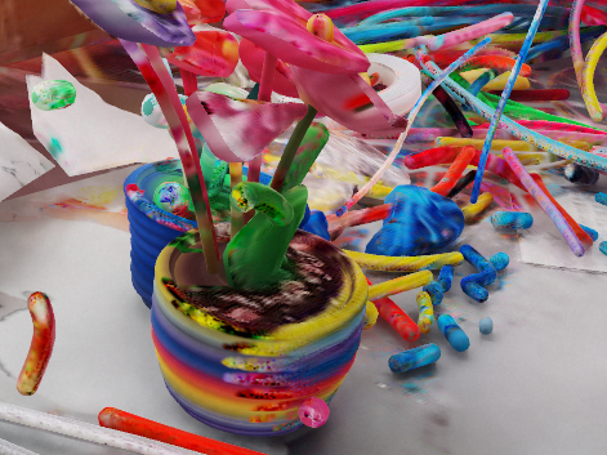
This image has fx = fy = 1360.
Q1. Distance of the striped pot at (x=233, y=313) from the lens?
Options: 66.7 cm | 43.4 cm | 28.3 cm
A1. 43.4 cm

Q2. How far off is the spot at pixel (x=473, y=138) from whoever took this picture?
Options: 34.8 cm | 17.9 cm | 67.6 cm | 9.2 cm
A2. 67.6 cm

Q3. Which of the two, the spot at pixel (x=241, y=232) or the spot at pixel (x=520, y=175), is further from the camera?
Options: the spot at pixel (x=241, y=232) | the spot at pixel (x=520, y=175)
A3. the spot at pixel (x=520, y=175)

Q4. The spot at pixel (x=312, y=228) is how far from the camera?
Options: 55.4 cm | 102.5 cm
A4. 55.4 cm

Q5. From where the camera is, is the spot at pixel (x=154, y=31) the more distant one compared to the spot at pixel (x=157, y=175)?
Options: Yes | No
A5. No

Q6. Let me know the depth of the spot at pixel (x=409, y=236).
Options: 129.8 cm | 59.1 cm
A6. 59.1 cm

